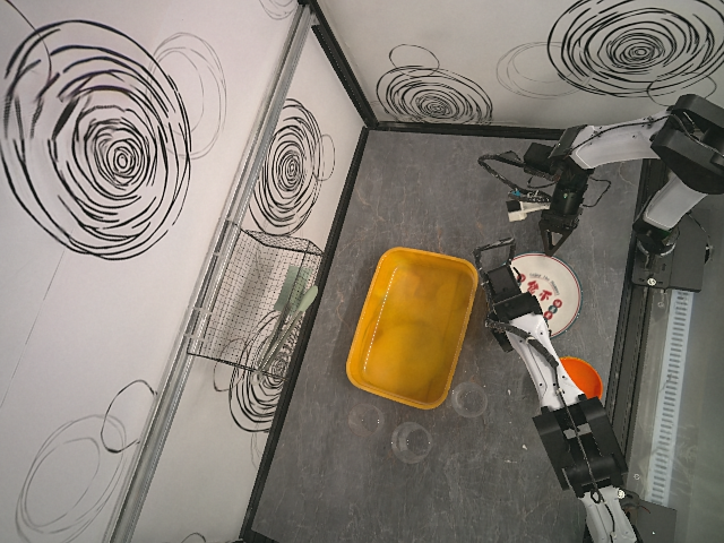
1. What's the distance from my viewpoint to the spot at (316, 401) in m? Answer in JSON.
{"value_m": 1.223}
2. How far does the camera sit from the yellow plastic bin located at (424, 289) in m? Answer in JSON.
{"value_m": 1.214}
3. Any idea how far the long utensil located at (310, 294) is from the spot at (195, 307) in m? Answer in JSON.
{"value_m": 0.215}
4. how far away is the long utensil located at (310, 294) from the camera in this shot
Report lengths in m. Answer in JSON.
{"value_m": 0.918}
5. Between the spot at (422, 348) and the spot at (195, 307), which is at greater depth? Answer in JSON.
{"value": "spot at (422, 348)"}
